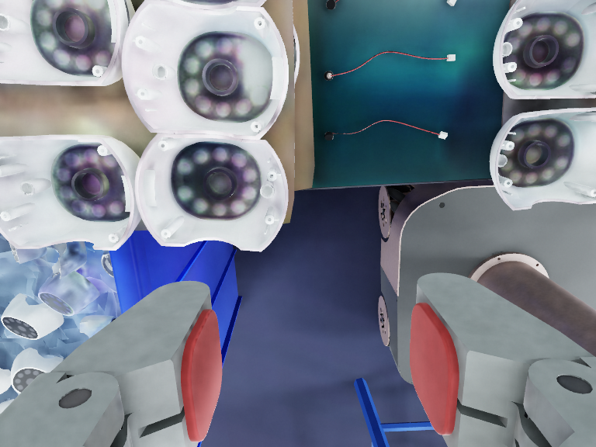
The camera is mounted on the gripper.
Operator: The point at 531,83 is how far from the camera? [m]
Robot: 0.274 metres
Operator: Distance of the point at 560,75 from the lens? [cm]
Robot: 27.3 centimetres
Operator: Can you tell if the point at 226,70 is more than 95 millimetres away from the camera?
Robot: yep
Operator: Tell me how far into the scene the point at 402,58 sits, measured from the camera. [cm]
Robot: 27.5 centimetres
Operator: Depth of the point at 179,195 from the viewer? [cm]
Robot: 24.8 centimetres
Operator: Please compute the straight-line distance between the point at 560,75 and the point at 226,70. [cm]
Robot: 22.6 centimetres
